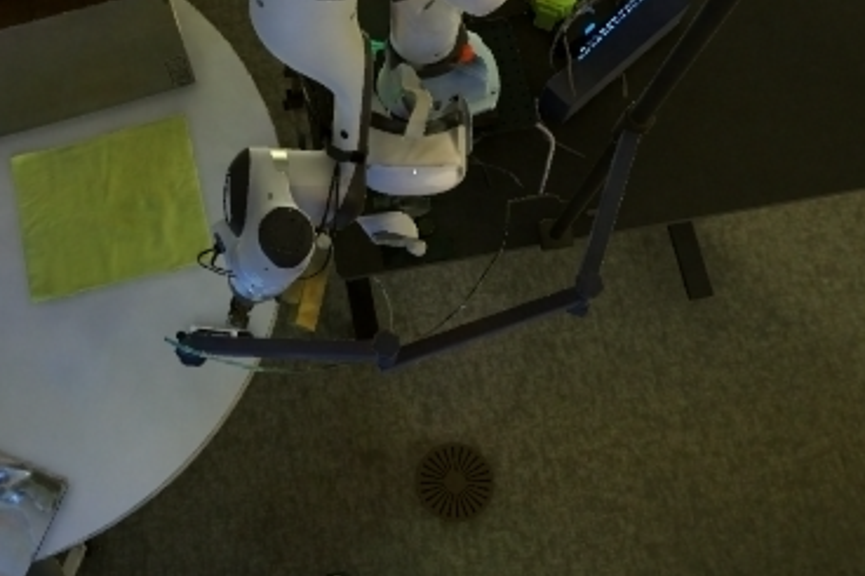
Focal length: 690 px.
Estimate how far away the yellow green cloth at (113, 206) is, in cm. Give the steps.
True size ~ 35.6 cm
Edge pixels: (21, 228), (199, 187)
Size in the image = sqrt((199 - 21)**2 + (228 - 187)**2) = 183 px
Distance = focal length * true size / size in the image = 690 * 35.6 / 183 = 134.2 cm
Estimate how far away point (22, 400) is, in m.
1.282
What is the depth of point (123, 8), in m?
1.175
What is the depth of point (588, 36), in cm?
132.4
